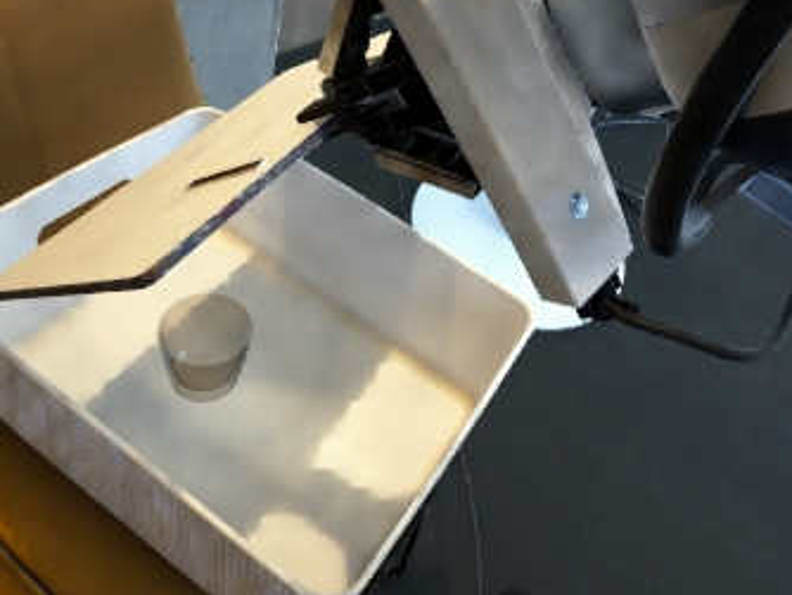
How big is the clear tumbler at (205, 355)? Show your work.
True size ~ 9.3 cm
Edges: (205, 293), (205, 402)
Apparent size = 402 - 293 = 109 px
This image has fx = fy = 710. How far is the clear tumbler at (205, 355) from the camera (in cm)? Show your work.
Depth = focal length * true size / apparent size = 710 * 9.3 / 109 = 60.6 cm
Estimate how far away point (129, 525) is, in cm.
53.9
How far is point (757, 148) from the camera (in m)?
0.168
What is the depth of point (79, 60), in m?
0.652
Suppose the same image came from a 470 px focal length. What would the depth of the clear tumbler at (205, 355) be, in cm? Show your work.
Depth = focal length * true size / apparent size = 470 * 9.3 / 109 = 40.1 cm
